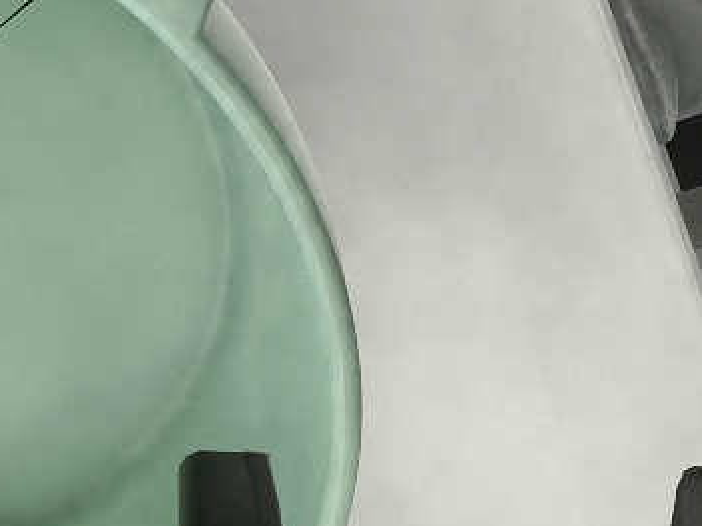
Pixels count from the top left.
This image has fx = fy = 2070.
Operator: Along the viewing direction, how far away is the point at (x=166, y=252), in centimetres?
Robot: 23.7
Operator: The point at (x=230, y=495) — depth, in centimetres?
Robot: 15.4
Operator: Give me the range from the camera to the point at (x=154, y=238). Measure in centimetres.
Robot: 23.7
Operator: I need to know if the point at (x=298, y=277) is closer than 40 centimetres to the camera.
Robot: Yes.
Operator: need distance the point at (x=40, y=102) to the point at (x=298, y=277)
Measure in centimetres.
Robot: 3.5
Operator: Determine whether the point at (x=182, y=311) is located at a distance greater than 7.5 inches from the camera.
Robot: Yes.
